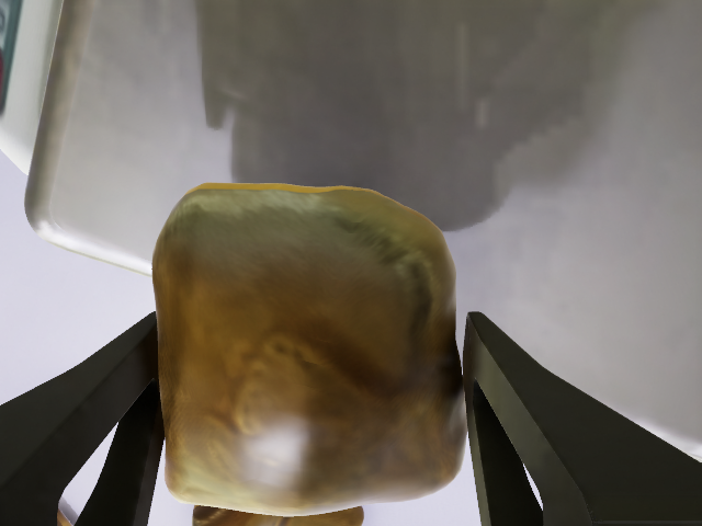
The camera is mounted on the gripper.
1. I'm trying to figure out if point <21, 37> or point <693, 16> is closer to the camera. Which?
point <693, 16>
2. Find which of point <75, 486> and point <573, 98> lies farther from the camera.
point <75, 486>
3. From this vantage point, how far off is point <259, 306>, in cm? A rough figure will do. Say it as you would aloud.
fourteen centimetres
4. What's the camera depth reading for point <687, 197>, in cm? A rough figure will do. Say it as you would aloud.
nineteen centimetres
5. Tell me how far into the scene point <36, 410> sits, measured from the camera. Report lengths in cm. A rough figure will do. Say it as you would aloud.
twelve centimetres
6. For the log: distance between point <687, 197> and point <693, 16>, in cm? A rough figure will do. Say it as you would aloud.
four centimetres
